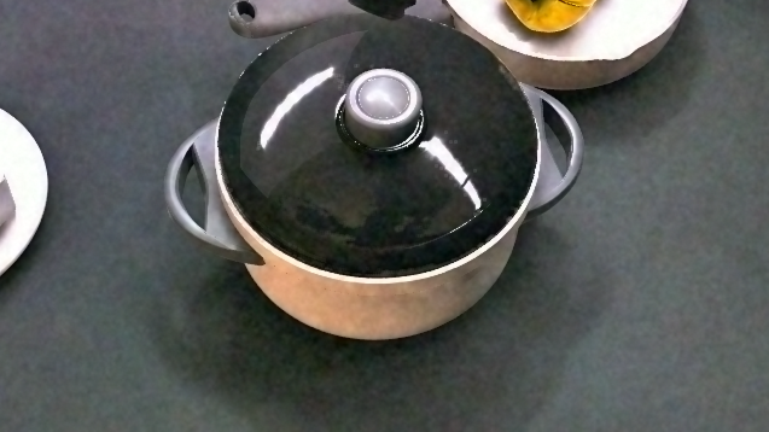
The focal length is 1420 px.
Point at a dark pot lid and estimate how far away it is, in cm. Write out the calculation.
Pixel: (432, 152)
Opposite edges: (217, 136), (537, 155)
Span in the image = √((537 − 217)² + (155 − 136)²) = 321 px
True span ≈ 11.2 cm
Distance = focal length × true span / span in the image = 1420 × 11.2 / 321 = 49.5 cm
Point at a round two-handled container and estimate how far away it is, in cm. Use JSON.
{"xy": [378, 302], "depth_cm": 48.9}
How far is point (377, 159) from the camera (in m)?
0.491
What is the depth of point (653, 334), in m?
0.537
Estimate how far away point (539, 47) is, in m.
0.618
